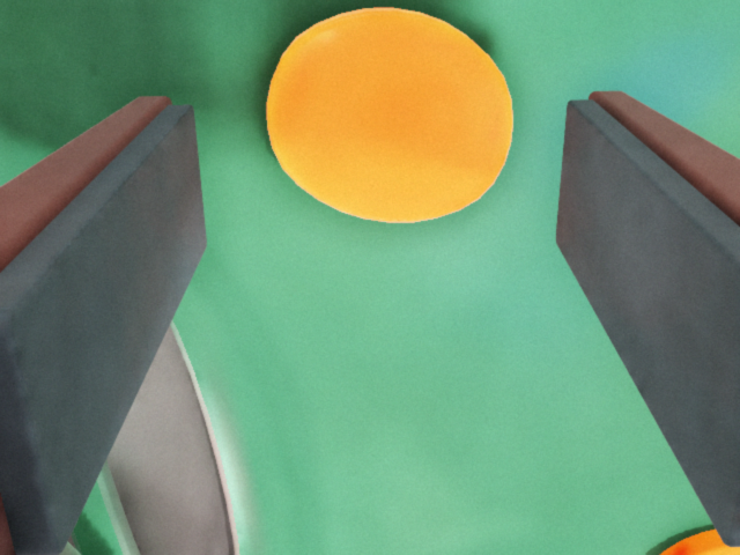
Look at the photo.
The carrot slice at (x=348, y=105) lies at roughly 0.129 meters from the camera.
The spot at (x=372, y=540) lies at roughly 0.171 meters from the camera.
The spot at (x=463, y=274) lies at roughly 0.147 meters from the camera.
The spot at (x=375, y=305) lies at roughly 0.149 meters from the camera.
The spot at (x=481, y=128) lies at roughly 0.130 meters from the camera.
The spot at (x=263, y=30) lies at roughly 0.129 meters from the camera.
